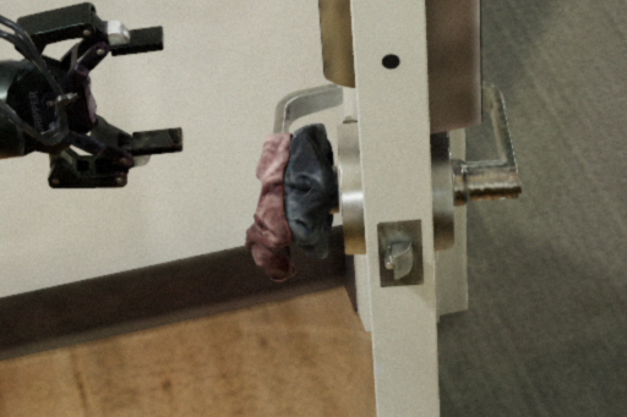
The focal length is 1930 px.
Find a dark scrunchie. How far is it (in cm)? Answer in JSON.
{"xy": [311, 144], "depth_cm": 130.3}
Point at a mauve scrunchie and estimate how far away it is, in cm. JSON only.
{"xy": [271, 250], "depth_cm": 131.8}
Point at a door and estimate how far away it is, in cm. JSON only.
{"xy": [418, 78], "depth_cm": 119.0}
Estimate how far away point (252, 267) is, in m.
2.62
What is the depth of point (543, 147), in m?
2.87
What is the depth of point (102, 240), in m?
2.53
